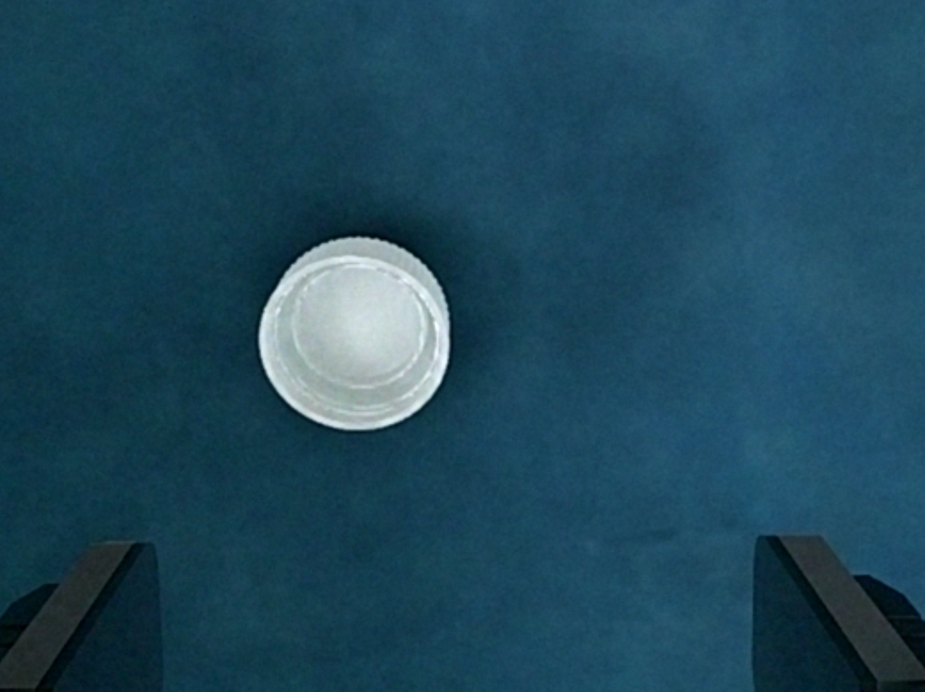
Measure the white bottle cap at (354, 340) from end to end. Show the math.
Real size ≈ 3.1 cm
Endpoints: (354, 237), (354, 428)
Apparent size = 428 − 237 = 191 px
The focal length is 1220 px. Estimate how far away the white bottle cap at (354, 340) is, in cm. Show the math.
Distance from the camera = focal length × real size ÷ apparent size = 1220 × 3.1 ÷ 191 = 19.8 cm
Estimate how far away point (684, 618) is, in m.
0.217
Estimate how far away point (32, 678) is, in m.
0.112
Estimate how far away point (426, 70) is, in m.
0.188
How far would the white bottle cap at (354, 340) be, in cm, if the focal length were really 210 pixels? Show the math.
Distance from the camera = focal length × real size ÷ apparent size = 210 × 3.1 ÷ 191 = 3.4 cm
